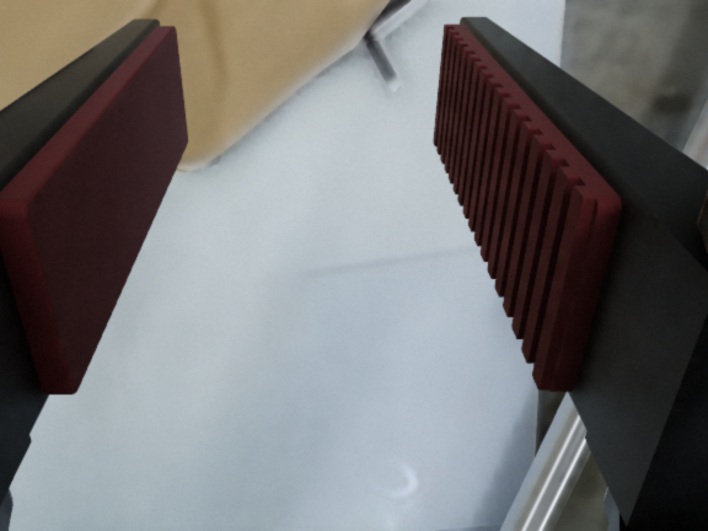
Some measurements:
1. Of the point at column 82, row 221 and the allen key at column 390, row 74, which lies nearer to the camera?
The point at column 82, row 221
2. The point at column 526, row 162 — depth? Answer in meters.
0.072 meters
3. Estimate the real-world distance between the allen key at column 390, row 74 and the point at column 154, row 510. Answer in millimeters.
185 millimeters
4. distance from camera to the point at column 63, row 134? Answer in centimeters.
6.6 centimeters
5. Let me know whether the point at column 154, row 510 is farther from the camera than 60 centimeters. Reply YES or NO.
NO
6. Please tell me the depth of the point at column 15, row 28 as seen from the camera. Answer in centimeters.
19.5 centimeters
